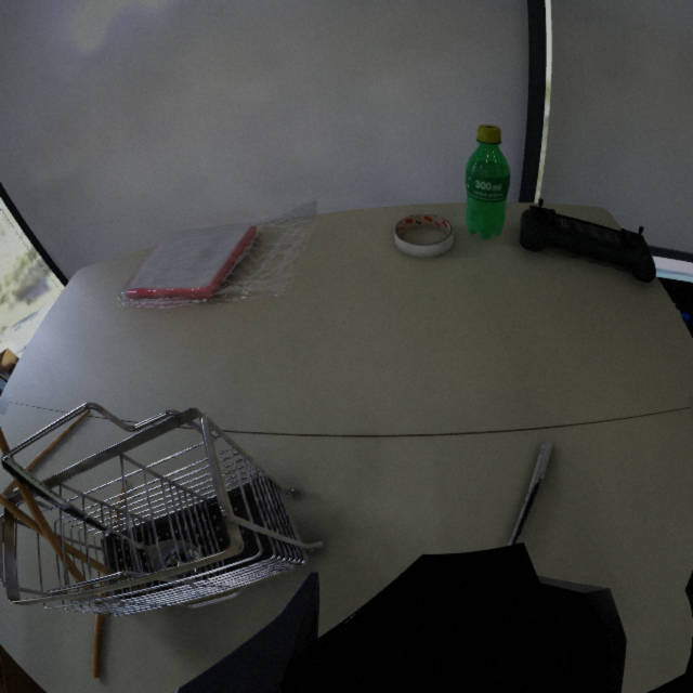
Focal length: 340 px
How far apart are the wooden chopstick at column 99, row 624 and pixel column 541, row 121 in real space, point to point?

It's about 109.5 cm.

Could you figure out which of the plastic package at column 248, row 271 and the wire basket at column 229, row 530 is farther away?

It would be the plastic package.

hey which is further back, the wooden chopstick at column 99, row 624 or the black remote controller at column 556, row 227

The black remote controller, I'd say.

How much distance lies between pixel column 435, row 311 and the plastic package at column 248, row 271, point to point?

About 27.1 cm apart.

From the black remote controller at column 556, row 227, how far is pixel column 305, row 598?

I'd say 49.6 cm.

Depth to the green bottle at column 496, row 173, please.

That's 35.7 cm.

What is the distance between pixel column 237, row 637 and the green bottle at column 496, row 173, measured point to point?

Approximately 55.3 cm.

